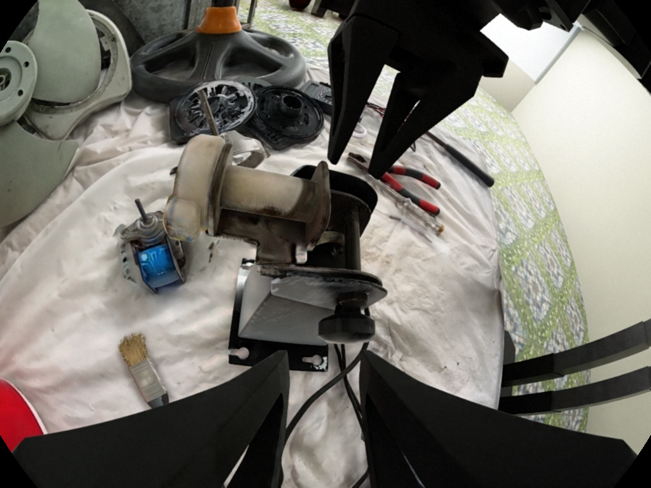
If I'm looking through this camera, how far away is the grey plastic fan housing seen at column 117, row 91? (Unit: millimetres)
About 278 millimetres.
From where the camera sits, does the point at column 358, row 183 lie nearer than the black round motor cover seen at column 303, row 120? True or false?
True.
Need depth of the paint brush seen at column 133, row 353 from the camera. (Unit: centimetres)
About 17.5 centimetres.
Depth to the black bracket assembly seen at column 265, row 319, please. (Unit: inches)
About 6.7 inches.
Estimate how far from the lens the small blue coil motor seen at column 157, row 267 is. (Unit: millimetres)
About 196 millimetres.
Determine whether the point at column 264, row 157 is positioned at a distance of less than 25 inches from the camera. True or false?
True.
